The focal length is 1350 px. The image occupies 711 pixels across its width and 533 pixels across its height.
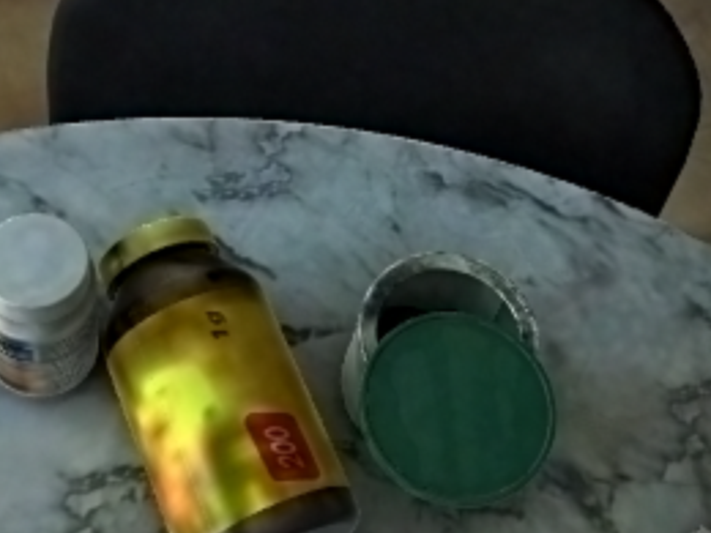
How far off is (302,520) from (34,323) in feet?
0.46

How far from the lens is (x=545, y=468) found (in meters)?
0.67

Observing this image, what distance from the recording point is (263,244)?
701 mm

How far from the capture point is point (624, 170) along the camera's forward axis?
85.8cm

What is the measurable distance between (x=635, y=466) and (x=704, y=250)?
13.8cm

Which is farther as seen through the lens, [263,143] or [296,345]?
[263,143]

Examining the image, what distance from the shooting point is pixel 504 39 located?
0.79m

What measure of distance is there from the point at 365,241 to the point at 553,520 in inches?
6.72

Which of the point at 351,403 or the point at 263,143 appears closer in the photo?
the point at 351,403

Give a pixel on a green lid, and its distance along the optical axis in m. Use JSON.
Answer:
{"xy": [477, 386], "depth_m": 0.606}

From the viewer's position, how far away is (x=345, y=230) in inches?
28.05

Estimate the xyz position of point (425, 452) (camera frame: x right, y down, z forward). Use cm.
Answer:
(3.0, 8.0, 58.8)

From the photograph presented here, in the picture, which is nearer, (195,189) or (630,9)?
(195,189)

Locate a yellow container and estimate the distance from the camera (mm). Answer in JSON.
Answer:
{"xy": [250, 422], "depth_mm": 571}

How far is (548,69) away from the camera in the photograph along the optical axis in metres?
0.80

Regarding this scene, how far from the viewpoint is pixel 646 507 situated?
2.189 ft

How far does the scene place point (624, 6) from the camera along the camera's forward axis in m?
0.76

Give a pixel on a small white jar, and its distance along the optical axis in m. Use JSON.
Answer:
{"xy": [23, 351], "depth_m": 0.595}

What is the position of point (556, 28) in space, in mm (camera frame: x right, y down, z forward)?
(117, -138, 774)

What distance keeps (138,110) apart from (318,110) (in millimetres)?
114
